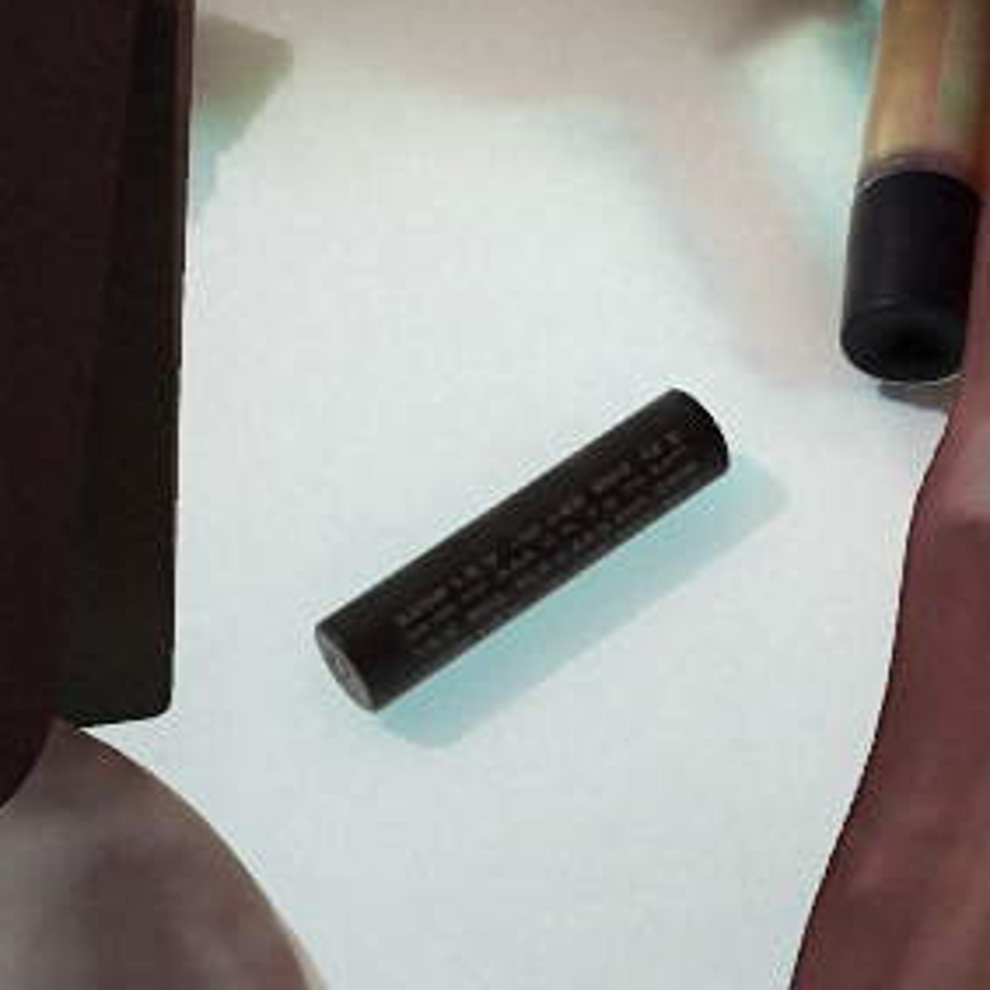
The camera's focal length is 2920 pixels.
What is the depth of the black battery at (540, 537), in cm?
28.4
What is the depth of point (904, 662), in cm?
16.9
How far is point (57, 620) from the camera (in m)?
0.134
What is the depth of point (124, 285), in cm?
17.9
